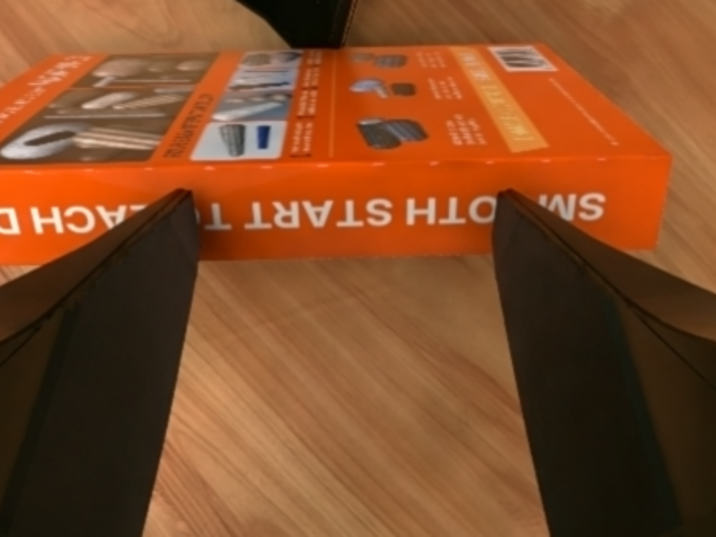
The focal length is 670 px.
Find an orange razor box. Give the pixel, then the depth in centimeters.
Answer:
(252, 132), 15.5 centimeters

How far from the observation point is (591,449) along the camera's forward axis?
101 millimetres

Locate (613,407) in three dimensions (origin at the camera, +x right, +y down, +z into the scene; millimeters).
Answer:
(33, 17, 92)

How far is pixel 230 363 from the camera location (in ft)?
0.79

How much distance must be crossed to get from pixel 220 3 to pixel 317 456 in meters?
0.16

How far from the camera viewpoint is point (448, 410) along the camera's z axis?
241mm

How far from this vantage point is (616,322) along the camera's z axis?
8.8cm

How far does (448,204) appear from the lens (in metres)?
0.14

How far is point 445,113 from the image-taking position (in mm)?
163

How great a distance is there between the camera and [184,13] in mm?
236

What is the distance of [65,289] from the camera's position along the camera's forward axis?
90 millimetres

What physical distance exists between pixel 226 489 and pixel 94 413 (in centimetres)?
15.0

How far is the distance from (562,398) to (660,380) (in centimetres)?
3.4

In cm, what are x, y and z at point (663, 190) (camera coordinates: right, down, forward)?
(6.6, -1.8, 14.5)
